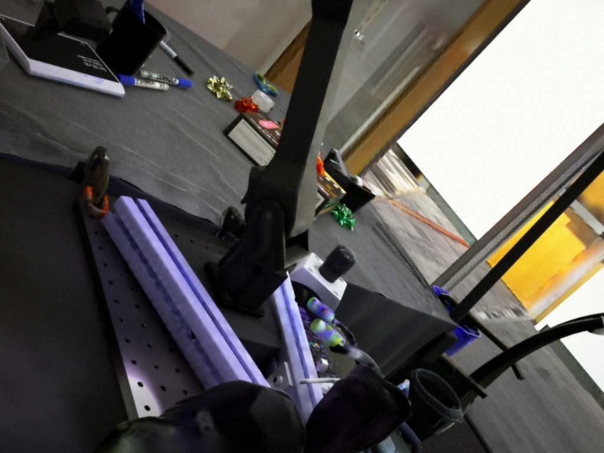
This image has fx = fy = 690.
Q: What distance separates the tape roll seen at (263, 102) from the flat rectangular box seen at (63, 50)?
A: 67.7 cm
Q: How far is the marker seen at (141, 73) located from the spot at pixel (306, 244)?
A: 62.4 cm
Q: how far away is the spot at pixel (351, 199) from the camera in this shot
A: 152.9 cm
Q: Which has the larger distance to the camera, the marker seen at (141, 73) or the flat rectangular box seen at (63, 50)?
A: the marker
Q: what depth is the gold bow seen at (217, 84) at
A: 151.1 cm
Q: Work out how far the tape roll seen at (263, 102) is from the camera's viewpoint.
A: 166.7 cm
Q: What's the camera depth reading for the spot at pixel (1, 180)?
A: 71.5 cm
